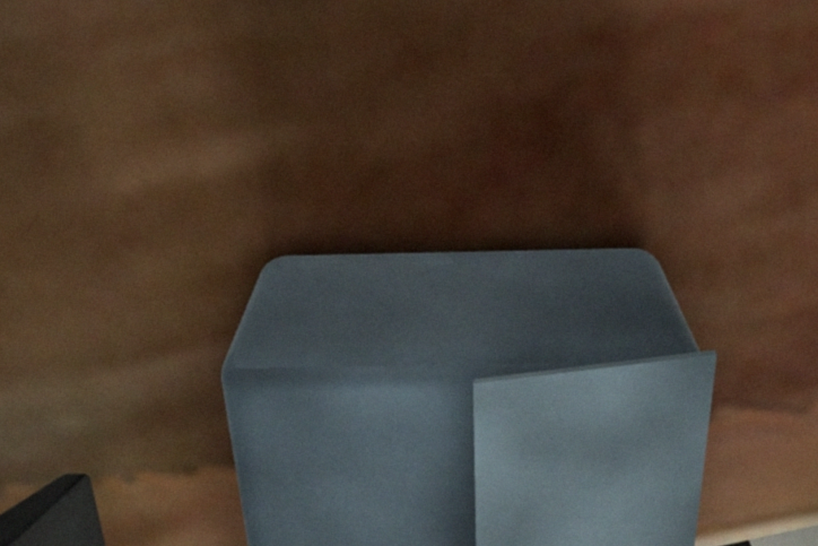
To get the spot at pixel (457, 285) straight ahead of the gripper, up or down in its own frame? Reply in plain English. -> In the tool frame, the vertical direction toward the spot at pixel (457, 285) is up.
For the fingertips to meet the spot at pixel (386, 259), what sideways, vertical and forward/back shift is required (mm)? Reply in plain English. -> 9 mm left, 29 mm up and 14 mm forward, relative to the hand.
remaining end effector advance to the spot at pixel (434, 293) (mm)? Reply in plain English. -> 5 mm.
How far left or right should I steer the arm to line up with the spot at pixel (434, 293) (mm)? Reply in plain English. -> From here, 3 mm left.
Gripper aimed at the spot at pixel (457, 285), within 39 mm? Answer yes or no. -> Yes
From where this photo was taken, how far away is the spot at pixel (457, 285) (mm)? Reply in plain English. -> Looks like 102 mm.
